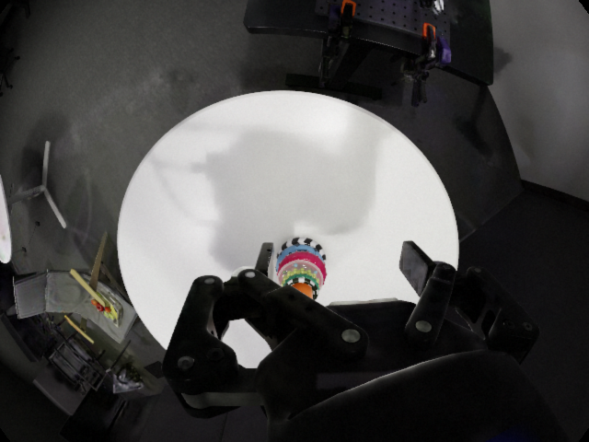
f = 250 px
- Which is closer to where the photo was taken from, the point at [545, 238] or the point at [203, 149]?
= point at [203, 149]
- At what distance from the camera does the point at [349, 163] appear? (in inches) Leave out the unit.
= 18.3
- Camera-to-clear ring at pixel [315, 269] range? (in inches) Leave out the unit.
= 16.7
